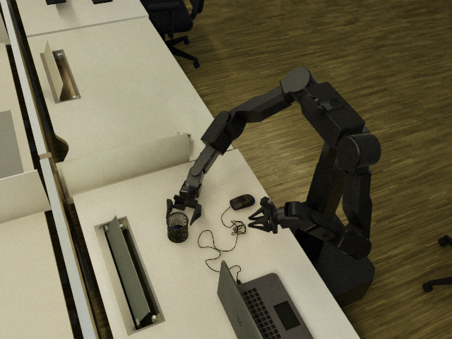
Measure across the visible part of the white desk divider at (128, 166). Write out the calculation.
Physical size ≈ 57.2 cm
Edge pixels: (62, 183), (189, 151)
Size in the image = √((189 − 62)² + (183 − 151)²) = 131 px
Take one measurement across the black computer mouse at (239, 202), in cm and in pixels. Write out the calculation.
Physical size ≈ 11.1 cm
Edge pixels: (230, 205), (254, 198)
Size in the image = √((254 − 230)² + (205 − 198)²) = 25 px
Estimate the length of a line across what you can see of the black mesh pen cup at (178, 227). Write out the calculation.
Physical size ≈ 7.9 cm
Edge pixels: (167, 227), (187, 227)
Size in the image = 187 − 167 = 20 px
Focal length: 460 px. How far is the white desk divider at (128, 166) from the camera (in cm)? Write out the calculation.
Distance from the camera = focal length × physical size / size in the image = 460 × 57.2 / 131 = 200.9 cm
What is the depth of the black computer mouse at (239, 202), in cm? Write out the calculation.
Distance from the camera = focal length × physical size / size in the image = 460 × 11.1 / 25 = 204.2 cm
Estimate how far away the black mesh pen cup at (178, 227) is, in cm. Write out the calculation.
Distance from the camera = focal length × physical size / size in the image = 460 × 7.9 / 20 = 181.7 cm
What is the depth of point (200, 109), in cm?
248.3
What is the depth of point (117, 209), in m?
1.955
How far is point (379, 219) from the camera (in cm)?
304.3
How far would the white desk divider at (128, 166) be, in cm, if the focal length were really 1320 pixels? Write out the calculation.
Distance from the camera = focal length × physical size / size in the image = 1320 × 57.2 / 131 = 576.4 cm
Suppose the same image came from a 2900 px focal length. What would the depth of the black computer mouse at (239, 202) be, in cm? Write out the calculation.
Distance from the camera = focal length × physical size / size in the image = 2900 × 11.1 / 25 = 1287.6 cm
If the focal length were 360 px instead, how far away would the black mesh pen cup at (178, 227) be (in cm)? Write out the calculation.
Distance from the camera = focal length × physical size / size in the image = 360 × 7.9 / 20 = 142.2 cm
